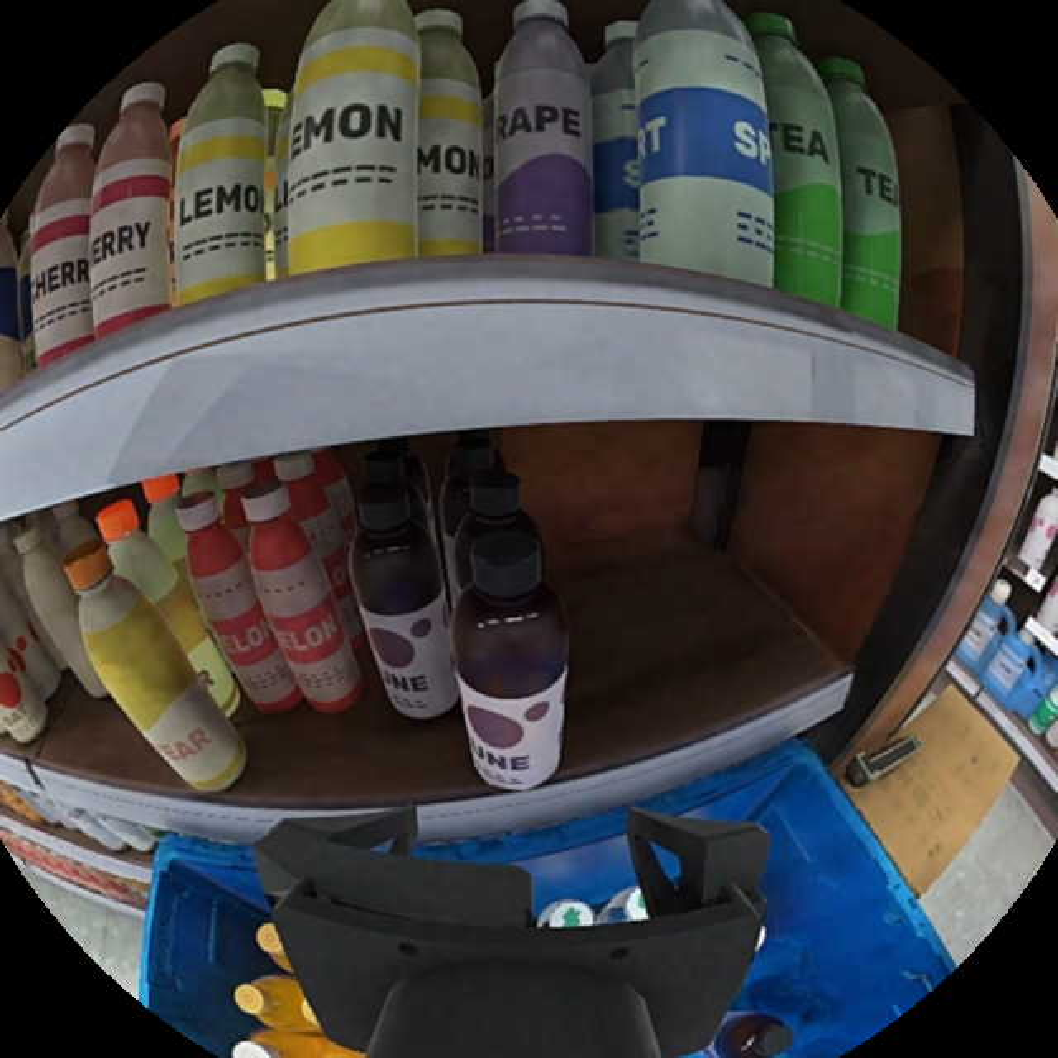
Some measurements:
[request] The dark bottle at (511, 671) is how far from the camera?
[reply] 19.6 cm
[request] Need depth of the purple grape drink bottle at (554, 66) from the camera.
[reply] 13.0 cm
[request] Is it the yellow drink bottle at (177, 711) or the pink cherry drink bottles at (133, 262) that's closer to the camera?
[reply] the pink cherry drink bottles
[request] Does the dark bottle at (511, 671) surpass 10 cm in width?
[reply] no
